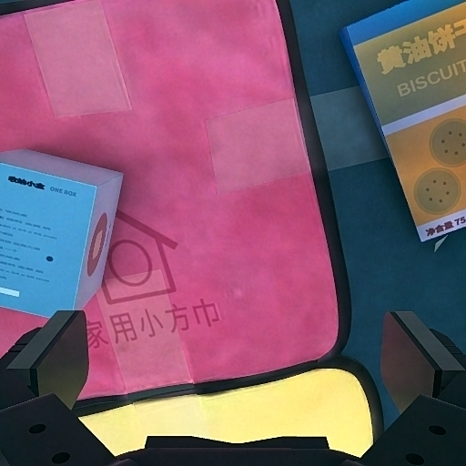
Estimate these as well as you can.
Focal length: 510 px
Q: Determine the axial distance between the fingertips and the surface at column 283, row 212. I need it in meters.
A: 0.217 m
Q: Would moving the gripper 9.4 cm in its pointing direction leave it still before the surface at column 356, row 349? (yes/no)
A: yes
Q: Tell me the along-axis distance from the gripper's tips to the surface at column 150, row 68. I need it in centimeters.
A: 21.8 cm
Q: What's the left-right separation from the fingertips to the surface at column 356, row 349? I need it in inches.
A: 3.7 in right
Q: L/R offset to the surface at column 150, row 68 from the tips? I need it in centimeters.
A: 5.6 cm left
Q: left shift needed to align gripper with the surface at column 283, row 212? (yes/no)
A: no
